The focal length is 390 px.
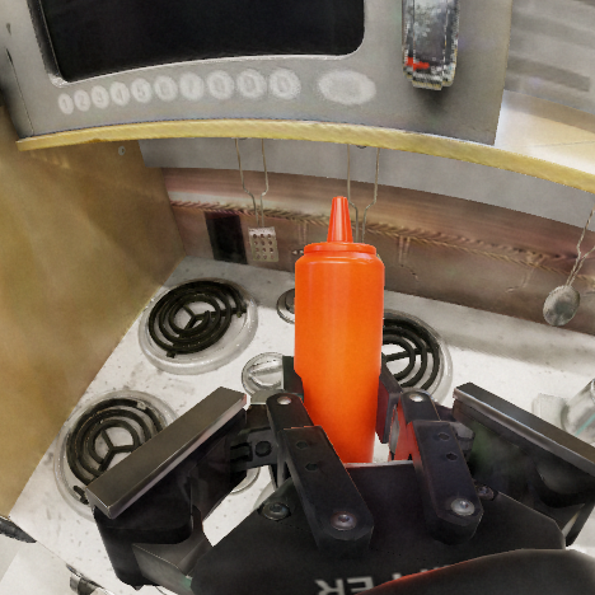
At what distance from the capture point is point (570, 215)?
274mm

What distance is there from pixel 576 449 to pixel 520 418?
0.068 feet

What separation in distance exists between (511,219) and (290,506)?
1.116 feet

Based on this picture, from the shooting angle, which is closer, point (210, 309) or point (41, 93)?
point (41, 93)

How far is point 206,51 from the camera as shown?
0.166 meters

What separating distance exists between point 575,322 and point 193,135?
0.427 meters

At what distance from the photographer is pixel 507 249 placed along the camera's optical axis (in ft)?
1.141

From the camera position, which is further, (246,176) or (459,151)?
(246,176)

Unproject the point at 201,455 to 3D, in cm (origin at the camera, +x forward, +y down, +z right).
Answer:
(9.2, 4.0, -2.4)

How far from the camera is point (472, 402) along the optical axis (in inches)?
4.48

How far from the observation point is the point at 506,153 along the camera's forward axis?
146 millimetres

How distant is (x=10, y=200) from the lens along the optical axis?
0.238m

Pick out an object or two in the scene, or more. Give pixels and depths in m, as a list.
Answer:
- hanging ladle (565, 295): 0.296 m
- sauce bottle (356, 275): 0.135 m
- microwave (366, 34): 0.134 m
- hanging slotted spatula (263, 232): 0.362 m

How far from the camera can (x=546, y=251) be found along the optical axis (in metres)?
0.331

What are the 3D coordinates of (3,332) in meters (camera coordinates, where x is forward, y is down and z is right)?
(0.250, 0.025, -0.235)

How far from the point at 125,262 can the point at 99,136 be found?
20.4cm

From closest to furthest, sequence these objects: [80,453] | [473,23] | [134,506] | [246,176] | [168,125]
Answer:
[134,506], [473,23], [168,125], [80,453], [246,176]

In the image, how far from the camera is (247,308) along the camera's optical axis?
41.2cm
